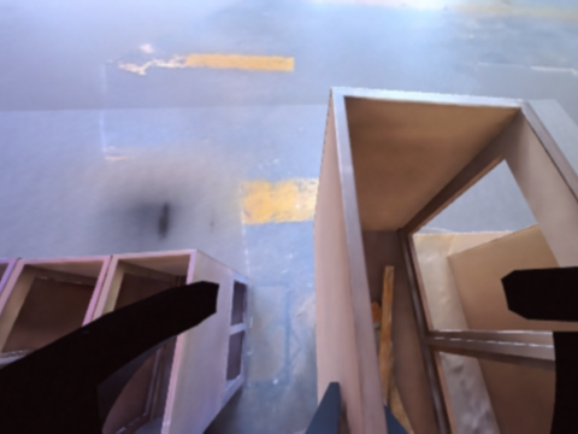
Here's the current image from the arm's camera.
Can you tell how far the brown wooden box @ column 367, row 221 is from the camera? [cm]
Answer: Its depth is about 25 cm.
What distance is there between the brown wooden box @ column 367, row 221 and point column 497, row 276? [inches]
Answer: About 6 in apart.
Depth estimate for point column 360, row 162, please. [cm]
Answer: About 16 cm from the camera.
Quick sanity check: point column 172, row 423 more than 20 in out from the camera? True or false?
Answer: False.
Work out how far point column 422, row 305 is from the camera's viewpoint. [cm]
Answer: Estimated at 22 cm.
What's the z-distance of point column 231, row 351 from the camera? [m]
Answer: 0.67 m.
